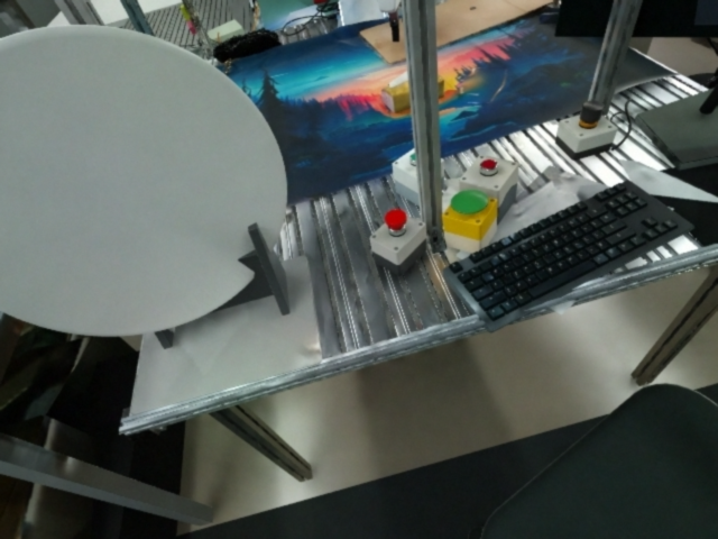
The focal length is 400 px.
[request] Distance from the control box seen at (587, 130) to the white paper seen at (655, 186), in meters?
[reply] 0.154 meters
[request] Who's closer to the camera, the control box seen at (587, 130) or the yellow button box seen at (468, 233)?
[reply] The yellow button box
[request] Tell me the distance between the camera and pixel (430, 527). In meters, please.
[reply] 1.055 meters
[request] how far apart pixel (430, 527) and the yellow button box seen at (468, 233)
In meters, please.
[reply] 0.853 meters
